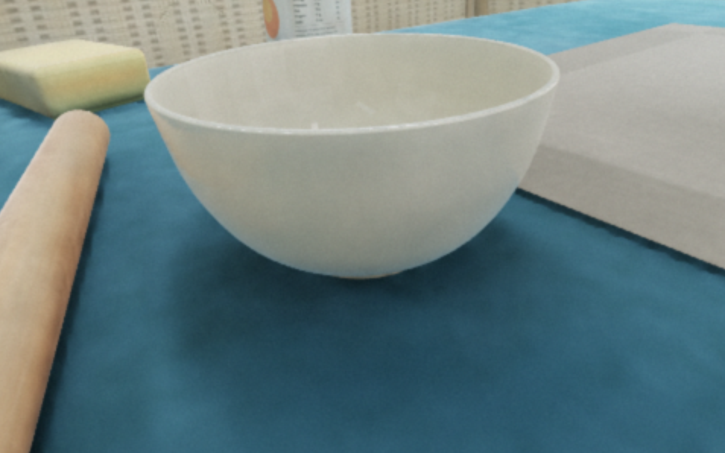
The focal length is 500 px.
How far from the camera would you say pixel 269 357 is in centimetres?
13.3

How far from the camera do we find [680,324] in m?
0.13

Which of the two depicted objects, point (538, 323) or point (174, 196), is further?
point (174, 196)

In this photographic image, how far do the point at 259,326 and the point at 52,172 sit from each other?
103 mm

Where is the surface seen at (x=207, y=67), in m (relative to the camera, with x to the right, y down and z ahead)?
(-0.053, -0.055, 0.174)

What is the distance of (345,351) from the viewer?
0.437ft

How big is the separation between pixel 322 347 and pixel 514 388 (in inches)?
1.94

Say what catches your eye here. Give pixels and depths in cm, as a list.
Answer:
- yellow sponge [28, 82]: 31.9 cm
- white bowl [353, 111]: 20.8 cm

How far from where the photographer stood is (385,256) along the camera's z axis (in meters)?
0.13

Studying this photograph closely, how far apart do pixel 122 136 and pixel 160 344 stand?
0.20m

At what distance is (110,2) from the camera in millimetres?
664

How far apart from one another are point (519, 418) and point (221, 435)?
6.5cm

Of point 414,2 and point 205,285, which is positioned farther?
point 414,2

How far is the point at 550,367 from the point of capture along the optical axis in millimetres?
124

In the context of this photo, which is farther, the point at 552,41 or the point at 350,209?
the point at 552,41

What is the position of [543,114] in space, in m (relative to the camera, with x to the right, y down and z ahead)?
(0.046, -0.028, 0.123)

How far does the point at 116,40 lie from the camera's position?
68.5 cm

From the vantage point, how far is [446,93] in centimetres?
19.5
